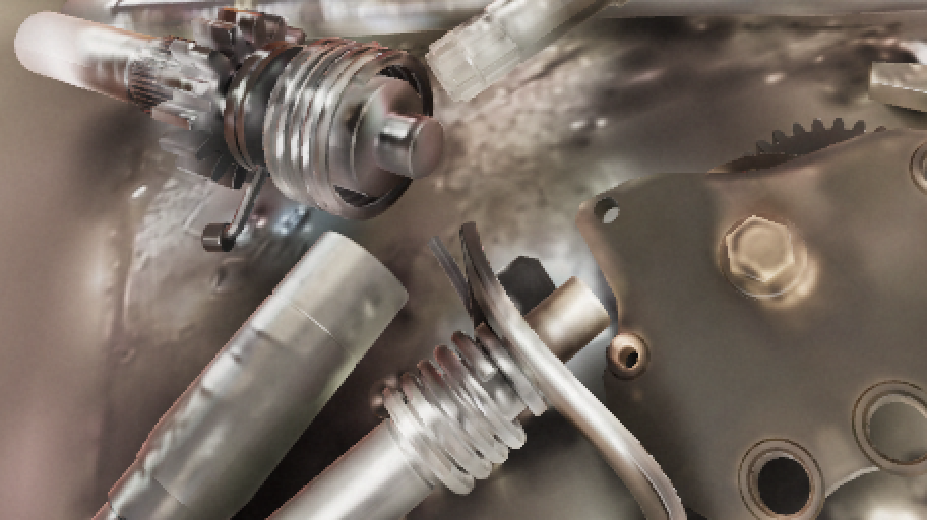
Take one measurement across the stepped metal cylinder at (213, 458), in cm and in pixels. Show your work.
Real size ≈ 2.3 cm
Edge pixels: (162, 418), (255, 491)
Size in pixels = √((255 - 162)² + (491 - 418)²) = 118 px
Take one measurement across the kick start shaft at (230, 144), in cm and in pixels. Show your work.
Real size ≈ 6.2 cm
Edge pixels: (226, 6), (234, 243)
Size in pixels = √((234 - 226)² + (243 - 6)²) = 237 px
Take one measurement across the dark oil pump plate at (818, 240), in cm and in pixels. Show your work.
Real size ≈ 5.8 cm
Edge pixels: (776, 152), (834, 489)
Size in pixels = √((834 - 776)² + (489 - 152)²) = 342 px
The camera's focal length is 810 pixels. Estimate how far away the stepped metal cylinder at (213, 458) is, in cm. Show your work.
Depth = focal length · real size / size in pixels = 810 · 2.3 / 118 = 15.8 cm
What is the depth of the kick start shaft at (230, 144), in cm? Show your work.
Depth = focal length · real size / size in pixels = 810 · 6.2 / 237 = 21.2 cm
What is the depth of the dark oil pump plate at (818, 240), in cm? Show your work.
Depth = focal length · real size / size in pixels = 810 · 5.8 / 342 = 13.7 cm
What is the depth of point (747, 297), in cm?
14.1
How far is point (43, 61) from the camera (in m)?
0.25
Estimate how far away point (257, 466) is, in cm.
15.7
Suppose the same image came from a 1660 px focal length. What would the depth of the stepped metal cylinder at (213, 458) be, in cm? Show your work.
Depth = focal length · real size / size in pixels = 1660 · 2.3 / 118 = 32.4 cm
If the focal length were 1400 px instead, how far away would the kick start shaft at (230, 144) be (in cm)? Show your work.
Depth = focal length · real size / size in pixels = 1400 · 6.2 / 237 = 36.6 cm
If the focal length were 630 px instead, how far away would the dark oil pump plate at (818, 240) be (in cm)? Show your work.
Depth = focal length · real size / size in pixels = 630 · 5.8 / 342 = 10.7 cm
